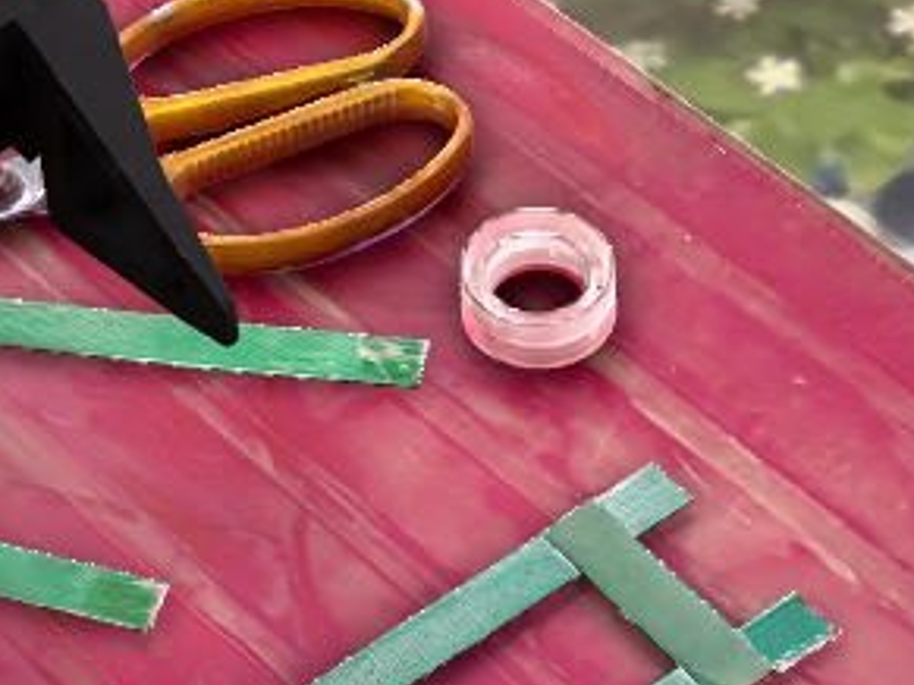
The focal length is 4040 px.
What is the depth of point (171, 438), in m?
1.02
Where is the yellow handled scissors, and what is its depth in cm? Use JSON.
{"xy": [369, 83], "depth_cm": 107.8}
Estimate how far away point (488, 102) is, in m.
1.08
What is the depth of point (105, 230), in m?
0.89
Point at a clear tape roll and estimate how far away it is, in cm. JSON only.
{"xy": [557, 240], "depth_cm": 102.5}
